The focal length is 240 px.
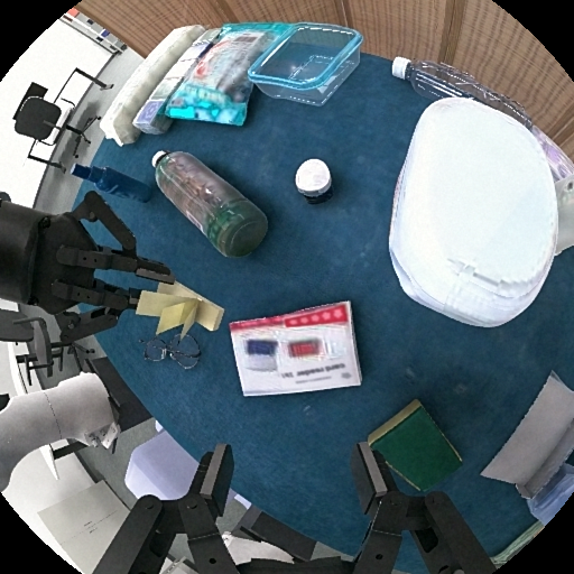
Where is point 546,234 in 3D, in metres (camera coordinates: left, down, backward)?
(-0.156, -0.031, -0.083)

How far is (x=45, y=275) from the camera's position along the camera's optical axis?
12.0 centimetres

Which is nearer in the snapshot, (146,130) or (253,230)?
(253,230)

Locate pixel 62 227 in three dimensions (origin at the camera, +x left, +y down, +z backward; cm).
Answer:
(16.5, -4.4, -12.0)

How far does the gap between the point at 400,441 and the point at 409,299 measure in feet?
0.485

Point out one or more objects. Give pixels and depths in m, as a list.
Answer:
- small jar (315, 172): 0.228 m
- large white plastic container (487, 175): 0.098 m
- clear food box (307, 73): 0.204 m

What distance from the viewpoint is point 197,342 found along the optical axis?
0.307m

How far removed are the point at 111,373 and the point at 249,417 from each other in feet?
1.292

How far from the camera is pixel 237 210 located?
225 mm

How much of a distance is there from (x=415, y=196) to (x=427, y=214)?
0.55 inches

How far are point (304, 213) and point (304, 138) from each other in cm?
10.3

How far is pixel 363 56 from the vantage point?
0.771 feet

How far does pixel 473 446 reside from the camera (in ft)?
0.614

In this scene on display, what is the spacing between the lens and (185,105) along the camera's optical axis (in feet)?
0.957

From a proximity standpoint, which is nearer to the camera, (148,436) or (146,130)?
(146,130)

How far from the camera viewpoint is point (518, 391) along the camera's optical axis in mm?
173

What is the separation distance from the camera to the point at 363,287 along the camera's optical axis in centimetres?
24.1

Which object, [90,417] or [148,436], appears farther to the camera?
[148,436]
